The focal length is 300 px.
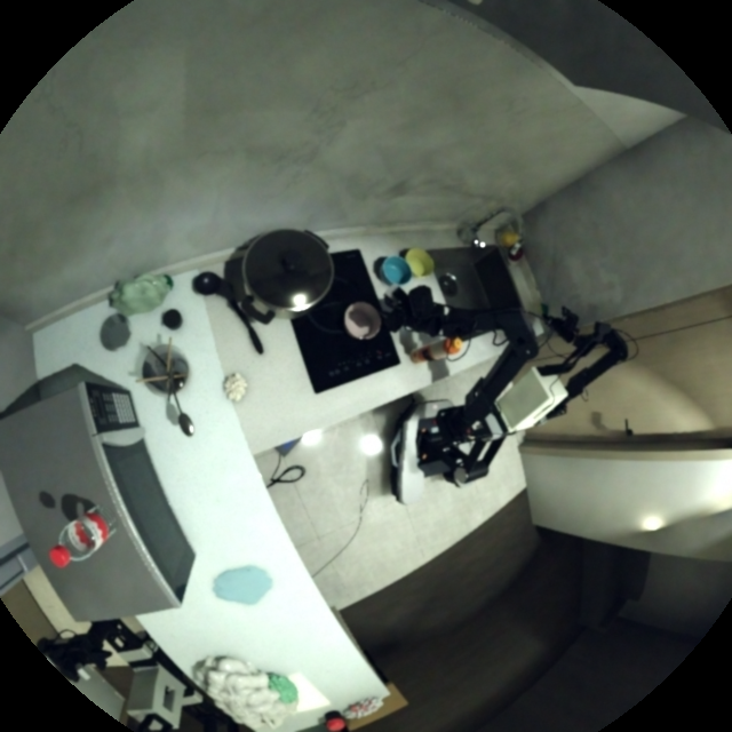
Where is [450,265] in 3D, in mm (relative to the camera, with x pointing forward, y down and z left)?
(1414, -507, -425)

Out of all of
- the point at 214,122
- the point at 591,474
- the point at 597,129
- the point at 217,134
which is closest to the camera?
the point at 214,122

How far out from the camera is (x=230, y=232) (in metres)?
0.702

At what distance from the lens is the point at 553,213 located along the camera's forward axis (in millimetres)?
1070

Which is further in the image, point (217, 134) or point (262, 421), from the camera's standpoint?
point (262, 421)

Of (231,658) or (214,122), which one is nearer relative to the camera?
(214,122)

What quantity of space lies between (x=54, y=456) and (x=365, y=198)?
3.341ft

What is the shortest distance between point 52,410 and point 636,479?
2.660m

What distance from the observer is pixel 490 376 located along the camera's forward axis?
800 mm

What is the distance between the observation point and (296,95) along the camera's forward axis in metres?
0.347

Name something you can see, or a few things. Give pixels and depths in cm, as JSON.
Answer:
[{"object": "water bottle", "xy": [93, 527], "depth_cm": 29.4}, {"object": "blue cloth", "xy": [240, 580], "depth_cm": 68.3}, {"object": "off-white lumpy mound", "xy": [247, 681], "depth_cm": 53.0}, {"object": "lidded pot", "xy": [269, 276], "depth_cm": 71.3}]

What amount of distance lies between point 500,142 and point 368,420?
157.2cm

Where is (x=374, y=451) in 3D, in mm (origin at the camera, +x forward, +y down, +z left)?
(1791, 525, -53)

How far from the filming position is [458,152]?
64.1cm

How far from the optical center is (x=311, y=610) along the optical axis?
2.463ft

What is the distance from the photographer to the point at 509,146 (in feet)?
2.083

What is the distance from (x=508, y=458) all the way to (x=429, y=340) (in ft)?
5.678

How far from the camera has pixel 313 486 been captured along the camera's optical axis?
1621 mm
